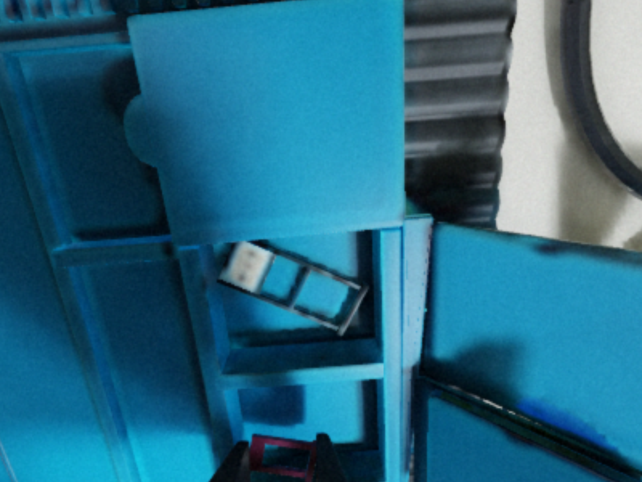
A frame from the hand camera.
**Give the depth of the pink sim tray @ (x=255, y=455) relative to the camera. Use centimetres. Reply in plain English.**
Measured from the camera, the pink sim tray @ (x=255, y=455) is 9.7 cm away.

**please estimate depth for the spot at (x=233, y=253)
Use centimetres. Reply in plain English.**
The estimated depth of the spot at (x=233, y=253) from the camera is 8.9 cm.

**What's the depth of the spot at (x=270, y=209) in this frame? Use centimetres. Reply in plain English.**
The distance from the camera to the spot at (x=270, y=209) is 7.6 cm.

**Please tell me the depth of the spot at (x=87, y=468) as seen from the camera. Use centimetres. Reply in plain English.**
From the viewpoint of this photo, the spot at (x=87, y=468) is 11.3 cm away.

